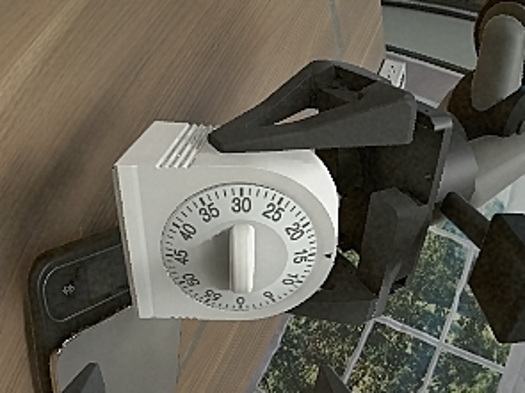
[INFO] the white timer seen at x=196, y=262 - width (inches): 3
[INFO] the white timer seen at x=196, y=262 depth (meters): 0.17
